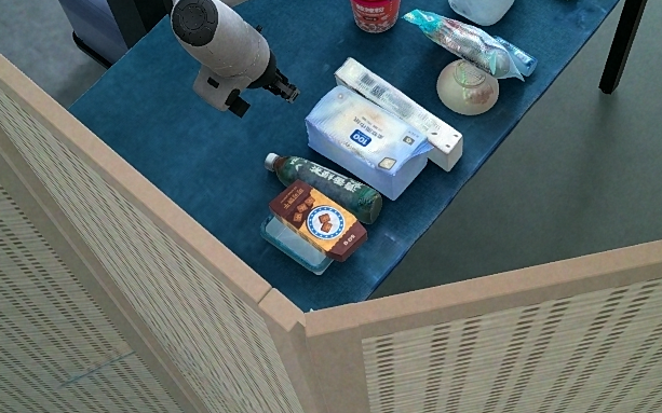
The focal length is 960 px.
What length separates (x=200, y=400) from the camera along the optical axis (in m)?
2.061

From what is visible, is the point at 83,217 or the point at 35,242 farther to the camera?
the point at 35,242

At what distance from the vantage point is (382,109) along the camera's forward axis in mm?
1705

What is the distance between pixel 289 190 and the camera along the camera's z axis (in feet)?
5.399

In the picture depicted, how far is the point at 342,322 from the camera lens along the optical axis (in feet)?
2.008

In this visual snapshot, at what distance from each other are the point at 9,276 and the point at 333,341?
0.974 meters

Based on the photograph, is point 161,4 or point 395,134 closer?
point 395,134

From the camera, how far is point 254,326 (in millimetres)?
818

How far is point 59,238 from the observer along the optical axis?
1335mm

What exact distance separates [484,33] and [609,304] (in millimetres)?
1095

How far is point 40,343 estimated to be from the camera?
5.698ft

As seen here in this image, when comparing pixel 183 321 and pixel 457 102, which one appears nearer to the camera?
pixel 183 321

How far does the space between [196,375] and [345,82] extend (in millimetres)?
597

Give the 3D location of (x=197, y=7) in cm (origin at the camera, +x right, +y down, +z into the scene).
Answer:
(-18.4, -27.4, 131.9)

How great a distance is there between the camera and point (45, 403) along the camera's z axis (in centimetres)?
206.9

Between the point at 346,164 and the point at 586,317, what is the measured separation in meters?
1.008

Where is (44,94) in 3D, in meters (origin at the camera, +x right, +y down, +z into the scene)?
(-0.212, -0.083, 0.711)
